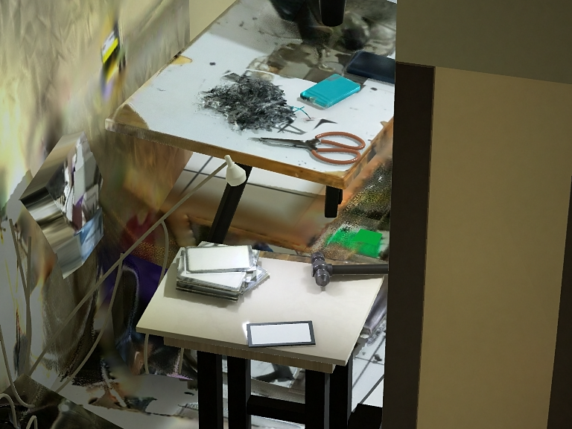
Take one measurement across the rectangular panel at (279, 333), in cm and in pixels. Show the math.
Actual size ≈ 11.3 cm
Opposite edges: (247, 335), (313, 332)
Size in the image = √((313 − 247)² + (335 − 332)²) = 66 px
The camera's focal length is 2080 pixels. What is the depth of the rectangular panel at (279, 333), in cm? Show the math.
Depth = focal length × actual size / size in the image = 2080 × 11.3 / 66 = 356.1 cm
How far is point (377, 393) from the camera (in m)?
4.406
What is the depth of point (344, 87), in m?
4.032
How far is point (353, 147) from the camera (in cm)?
385.3
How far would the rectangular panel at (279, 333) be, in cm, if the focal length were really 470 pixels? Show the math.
Depth = focal length × actual size / size in the image = 470 × 11.3 / 66 = 80.5 cm
